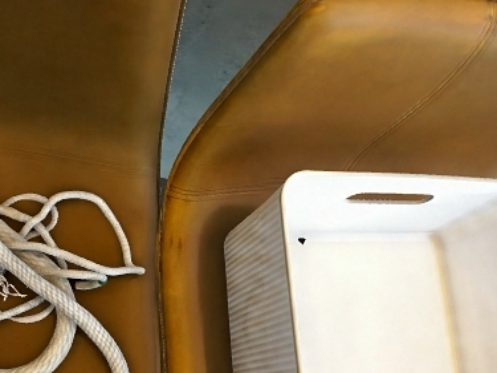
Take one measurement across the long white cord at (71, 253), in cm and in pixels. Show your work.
Actual size ~ 9.0 cm
Opposite edges: (59, 192), (78, 289)
Size in pixels = sqrt((78 - 59)**2 + (289 - 192)**2) = 99 px
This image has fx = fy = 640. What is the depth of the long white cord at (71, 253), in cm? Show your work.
Distance = focal length * actual size / size in pixels = 640 * 9.0 / 99 = 58.2 cm
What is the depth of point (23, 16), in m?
0.45
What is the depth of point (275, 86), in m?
0.51
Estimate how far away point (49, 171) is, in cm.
60.0
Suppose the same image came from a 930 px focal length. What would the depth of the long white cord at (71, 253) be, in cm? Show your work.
Distance = focal length * actual size / size in pixels = 930 * 9.0 / 99 = 84.5 cm
